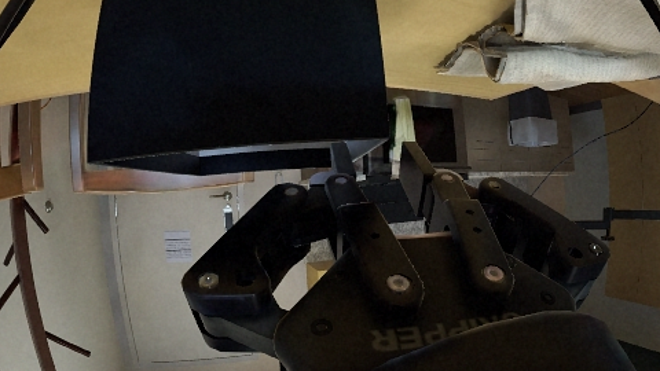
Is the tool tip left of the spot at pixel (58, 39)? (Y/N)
N
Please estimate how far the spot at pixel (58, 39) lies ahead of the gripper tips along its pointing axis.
About 7.5 centimeters, forward only.
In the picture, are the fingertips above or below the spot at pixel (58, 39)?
In the picture, the fingertips are below the spot at pixel (58, 39).
